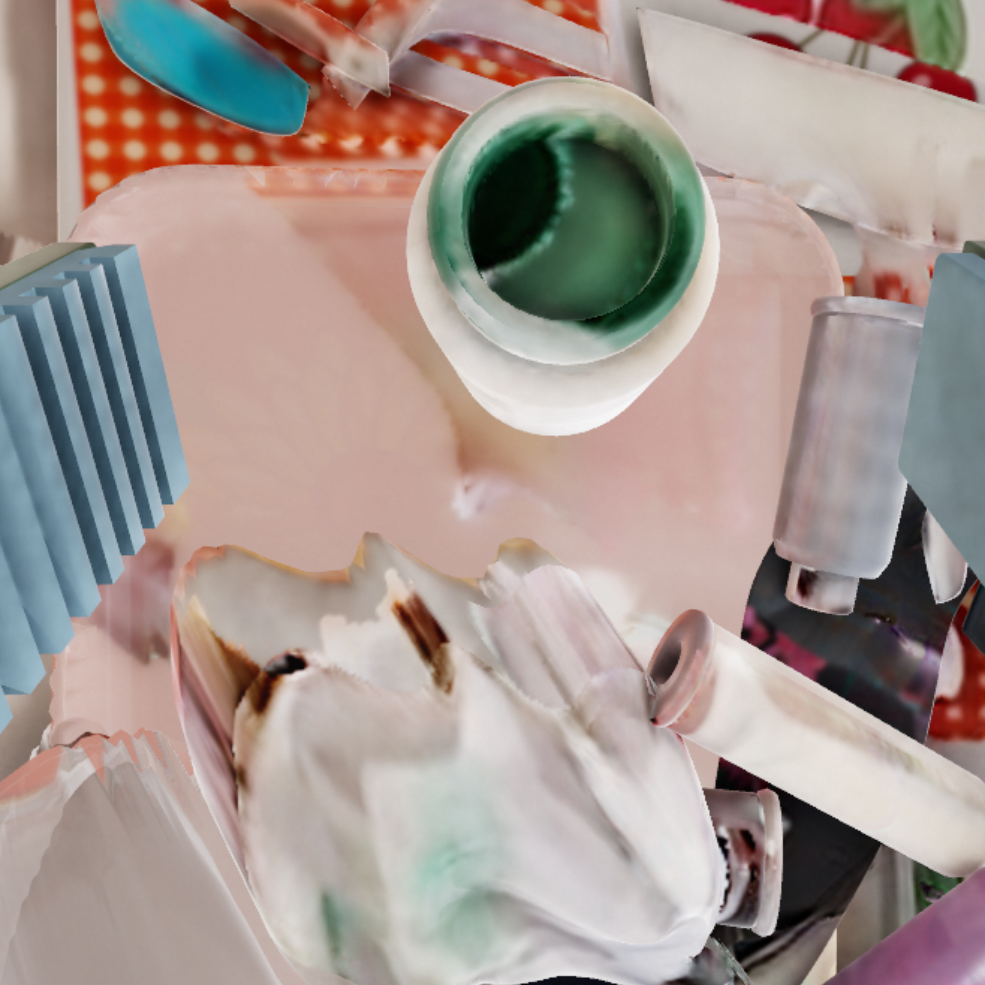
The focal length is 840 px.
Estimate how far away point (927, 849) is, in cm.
16.0
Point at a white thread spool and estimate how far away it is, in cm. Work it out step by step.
Location: (749, 725)
Edge pixels: (811, 805), (867, 712)
Size in pixels = √((867 - 811)² + (805 - 712)²) = 109 px
Physical size ≈ 2.1 cm
Distance from the camera = focal length × physical size / size in pixels = 840 × 2.1 / 109 = 16.2 cm
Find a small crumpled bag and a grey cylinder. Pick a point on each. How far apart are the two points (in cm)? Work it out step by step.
Small crumpled bag: at (530, 782), depth ≈ 15.3 cm
Grey cylinder: at (828, 502), depth ≈ 16.6 cm
Difference in the image plane ≈ 7.6 cm
Depth difference = 16.6 - 15.3 = 1.3 cm
Straight-line distance = √(difference in the image plane² + depth difference²) = √(7.6² + 1.3²) = 7.7 cm
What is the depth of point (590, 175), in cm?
8.1
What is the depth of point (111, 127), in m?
0.183
